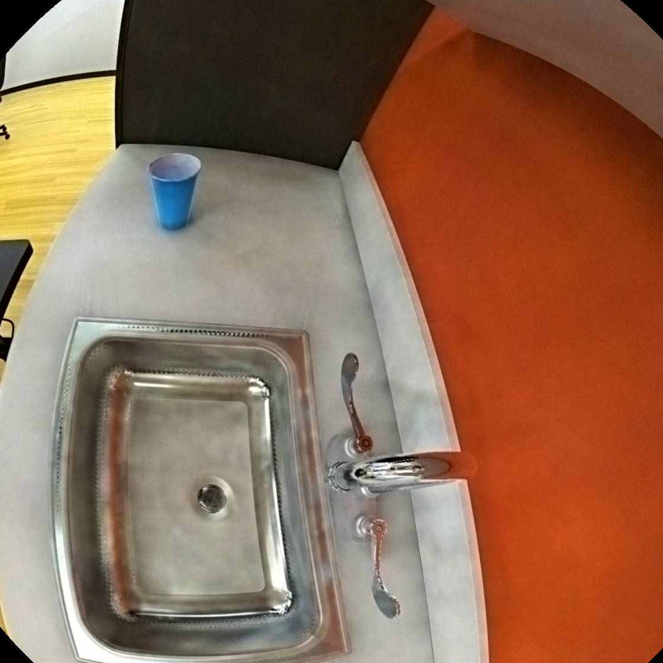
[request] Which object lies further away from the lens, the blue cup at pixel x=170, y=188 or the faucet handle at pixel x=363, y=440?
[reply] The blue cup
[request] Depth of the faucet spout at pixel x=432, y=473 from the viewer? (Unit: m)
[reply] Approx. 0.155 m
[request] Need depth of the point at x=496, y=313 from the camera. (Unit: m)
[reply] Approx. 0.302 m
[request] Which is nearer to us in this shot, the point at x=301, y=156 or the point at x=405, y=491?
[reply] The point at x=405, y=491
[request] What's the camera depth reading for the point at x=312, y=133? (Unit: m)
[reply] Approx. 0.656 m
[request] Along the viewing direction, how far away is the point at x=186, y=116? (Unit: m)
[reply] Approx. 0.547 m
